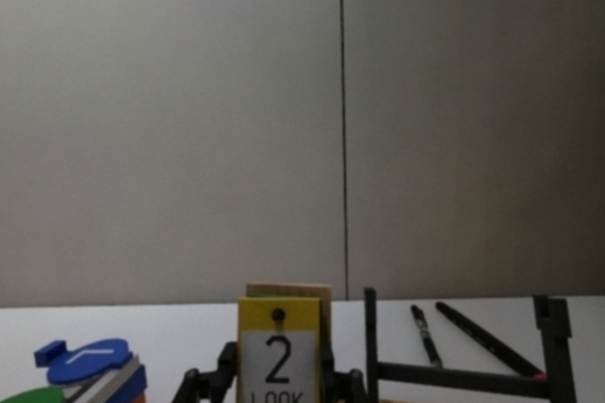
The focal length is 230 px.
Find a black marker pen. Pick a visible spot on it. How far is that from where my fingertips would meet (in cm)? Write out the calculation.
Where the fingertips would meet: at (277, 359), depth ≈ 14.9 cm
Black marker pen: at (493, 345), depth ≈ 25.6 cm
Ahead = object depth - fingertip depth = 25.6 - 14.9 = 10.7 cm
Right of the fingertips ≈ 23.0 cm
Down from the fingertips ≈ 4.9 cm
Distance = √(ahead² + right² + down²) = √(10.7² + 23.0² + 4.9²) = 25.8 cm
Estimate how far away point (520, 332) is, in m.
0.30
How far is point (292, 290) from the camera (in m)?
0.17
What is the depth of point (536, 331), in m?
0.30
